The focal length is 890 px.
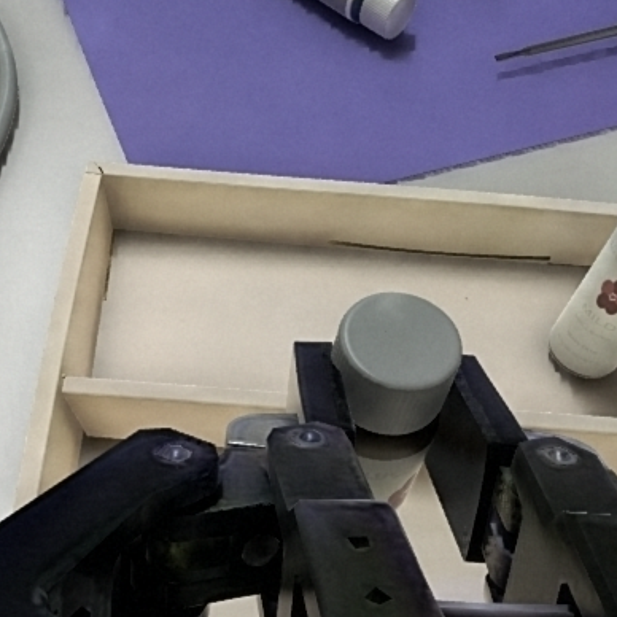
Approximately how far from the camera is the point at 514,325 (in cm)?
31.2

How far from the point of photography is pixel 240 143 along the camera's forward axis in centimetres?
34.9

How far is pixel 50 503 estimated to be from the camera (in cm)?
10.0

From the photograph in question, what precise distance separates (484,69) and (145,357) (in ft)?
0.671

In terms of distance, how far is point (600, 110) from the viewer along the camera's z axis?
388 millimetres

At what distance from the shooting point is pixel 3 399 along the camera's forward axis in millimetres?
269

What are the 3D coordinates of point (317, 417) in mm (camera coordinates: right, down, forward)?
(1, 16, 134)

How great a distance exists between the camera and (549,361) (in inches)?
11.99

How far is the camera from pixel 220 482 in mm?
119

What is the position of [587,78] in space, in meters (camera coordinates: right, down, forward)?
(0.117, -0.097, 0.400)

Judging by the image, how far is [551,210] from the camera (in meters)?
0.313

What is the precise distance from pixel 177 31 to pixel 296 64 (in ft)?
0.173

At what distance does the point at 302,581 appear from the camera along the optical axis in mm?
92

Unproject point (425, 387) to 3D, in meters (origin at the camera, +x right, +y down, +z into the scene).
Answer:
(0.019, 0.013, 0.145)

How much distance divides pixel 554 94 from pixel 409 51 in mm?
63
